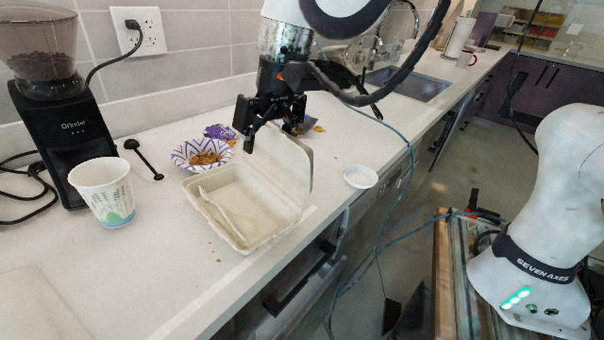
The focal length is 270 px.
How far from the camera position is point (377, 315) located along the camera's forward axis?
129.9 cm

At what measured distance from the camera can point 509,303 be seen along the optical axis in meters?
0.520

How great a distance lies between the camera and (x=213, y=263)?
1.555 ft

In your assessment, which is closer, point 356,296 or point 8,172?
point 8,172

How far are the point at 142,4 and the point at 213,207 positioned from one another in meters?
0.539

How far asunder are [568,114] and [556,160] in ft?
0.254

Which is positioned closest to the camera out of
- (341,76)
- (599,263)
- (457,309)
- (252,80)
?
(341,76)

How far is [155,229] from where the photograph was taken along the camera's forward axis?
0.518m

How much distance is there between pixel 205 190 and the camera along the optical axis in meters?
0.605

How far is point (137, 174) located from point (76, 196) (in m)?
0.147

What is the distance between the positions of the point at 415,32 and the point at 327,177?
114.2cm

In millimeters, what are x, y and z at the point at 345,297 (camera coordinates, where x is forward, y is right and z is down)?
(1358, 222, 643)

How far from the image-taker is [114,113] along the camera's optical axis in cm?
71.4

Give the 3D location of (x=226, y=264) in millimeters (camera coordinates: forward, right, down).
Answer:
(474, -134, 168)

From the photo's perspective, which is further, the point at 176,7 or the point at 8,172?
the point at 176,7

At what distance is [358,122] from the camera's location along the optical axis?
40.02 inches

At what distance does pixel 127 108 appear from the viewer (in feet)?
2.404

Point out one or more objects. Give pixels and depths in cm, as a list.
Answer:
- patterned paper cup (111,195): 45.9 cm
- black coffee grinder (52,123): 43.9 cm
- white round lid (368,176): 73.7 cm
- purple patterned paper bowl (184,154): 69.1 cm
- snacks (211,158): 68.6 cm
- beige takeaway container (269,191): 59.0 cm
